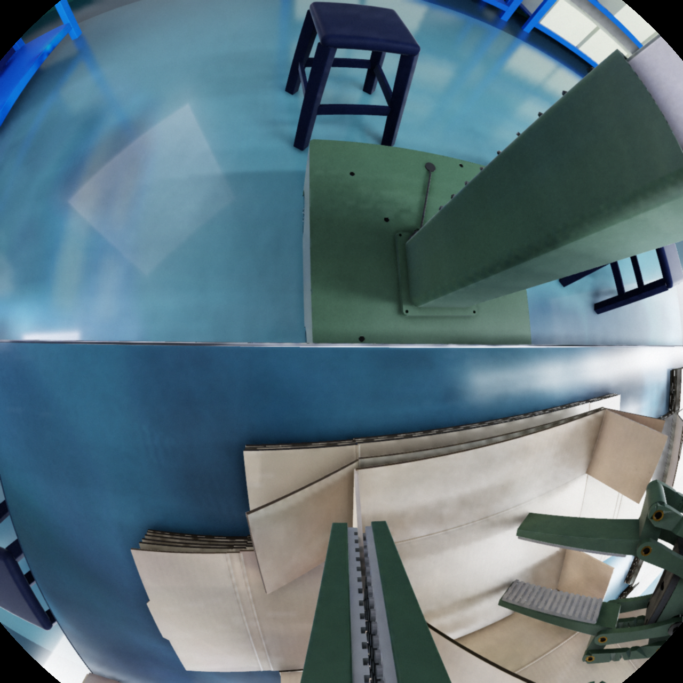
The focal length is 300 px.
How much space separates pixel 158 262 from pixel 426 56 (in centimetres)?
166.8

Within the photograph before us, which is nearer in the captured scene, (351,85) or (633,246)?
(633,246)

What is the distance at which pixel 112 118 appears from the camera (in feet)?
2.606

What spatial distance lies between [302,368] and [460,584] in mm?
160

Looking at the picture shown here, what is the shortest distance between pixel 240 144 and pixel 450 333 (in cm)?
94.3

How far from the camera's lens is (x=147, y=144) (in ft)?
2.704

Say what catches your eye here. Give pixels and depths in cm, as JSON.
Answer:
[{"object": "stool", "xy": [367, 19], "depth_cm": 51.5}]

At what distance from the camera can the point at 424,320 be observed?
61.5 cm

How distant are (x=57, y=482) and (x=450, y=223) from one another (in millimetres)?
528

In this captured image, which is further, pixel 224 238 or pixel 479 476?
pixel 224 238

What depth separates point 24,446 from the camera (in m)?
0.106

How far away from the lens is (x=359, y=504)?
0.307ft

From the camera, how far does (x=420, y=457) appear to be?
0.122m

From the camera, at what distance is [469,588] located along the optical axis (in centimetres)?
13.3

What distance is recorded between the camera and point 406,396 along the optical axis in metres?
0.149

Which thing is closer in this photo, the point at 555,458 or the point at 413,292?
the point at 555,458

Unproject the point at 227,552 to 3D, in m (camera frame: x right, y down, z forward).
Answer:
(-0.054, 0.100, 0.114)

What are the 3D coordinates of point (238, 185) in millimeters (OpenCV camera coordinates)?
(-342, -517, 880)
